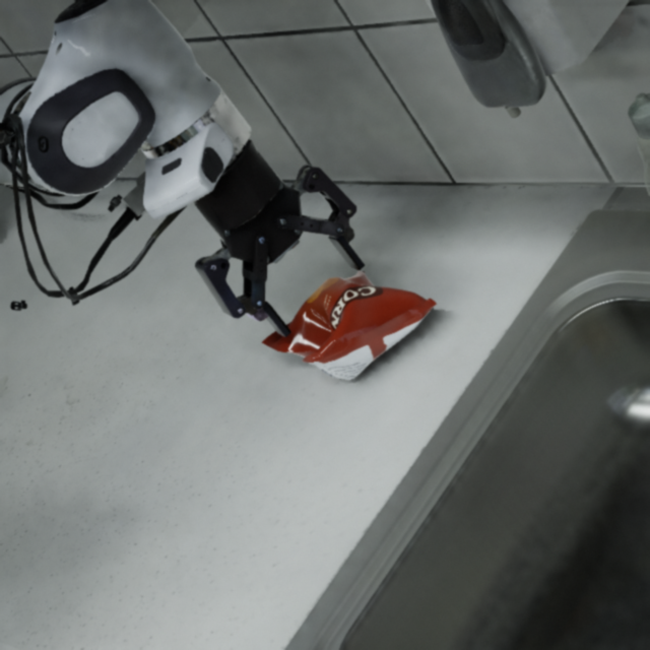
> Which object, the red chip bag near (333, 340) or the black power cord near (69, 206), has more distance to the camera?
the black power cord
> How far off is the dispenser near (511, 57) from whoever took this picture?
approx. 4.6 feet
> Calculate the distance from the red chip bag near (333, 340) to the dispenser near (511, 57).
approx. 1.1 feet
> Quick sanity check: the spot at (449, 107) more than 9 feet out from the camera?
no
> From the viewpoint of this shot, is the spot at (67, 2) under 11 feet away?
yes
